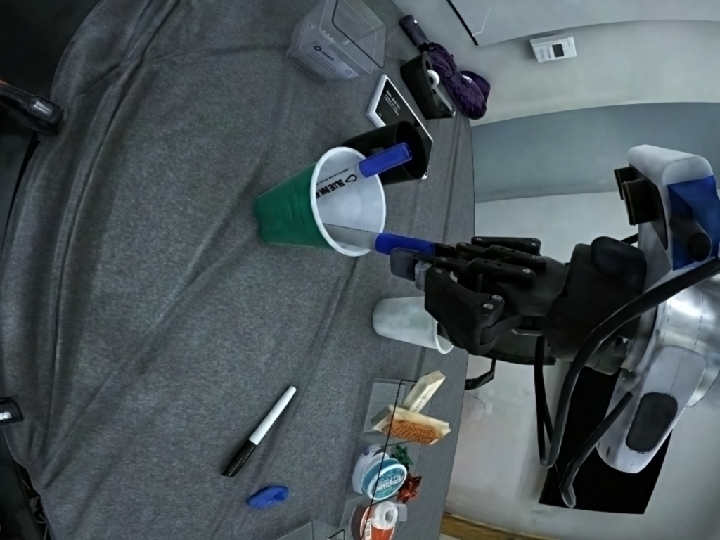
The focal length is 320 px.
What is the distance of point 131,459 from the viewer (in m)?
0.202

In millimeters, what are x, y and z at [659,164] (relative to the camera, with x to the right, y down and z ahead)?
(104, -37, 70)

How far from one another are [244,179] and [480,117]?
2.653 ft

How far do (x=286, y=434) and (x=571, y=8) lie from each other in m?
1.031

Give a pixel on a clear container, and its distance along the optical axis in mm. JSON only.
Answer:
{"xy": [354, 37], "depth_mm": 386}

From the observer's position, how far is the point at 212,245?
0.946 feet

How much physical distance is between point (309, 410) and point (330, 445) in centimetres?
7.9

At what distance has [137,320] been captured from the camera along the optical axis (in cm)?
22.9

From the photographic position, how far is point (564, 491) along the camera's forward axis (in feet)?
0.258

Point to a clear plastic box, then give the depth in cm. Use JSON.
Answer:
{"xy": [316, 61], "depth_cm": 34.7}

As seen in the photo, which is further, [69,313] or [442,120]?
[442,120]

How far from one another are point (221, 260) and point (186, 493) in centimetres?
25.7

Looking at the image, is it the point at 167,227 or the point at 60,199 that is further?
the point at 167,227

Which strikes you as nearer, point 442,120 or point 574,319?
point 574,319

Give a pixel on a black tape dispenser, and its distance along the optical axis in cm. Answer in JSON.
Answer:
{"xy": [420, 86], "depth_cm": 57.7}

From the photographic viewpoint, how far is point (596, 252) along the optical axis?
0.453 feet

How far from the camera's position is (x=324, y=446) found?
0.402 metres

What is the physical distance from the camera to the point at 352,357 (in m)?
0.452

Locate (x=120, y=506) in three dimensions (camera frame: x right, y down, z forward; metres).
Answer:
(-0.234, 0.231, 0.182)

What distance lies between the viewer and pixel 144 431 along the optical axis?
8.60 inches
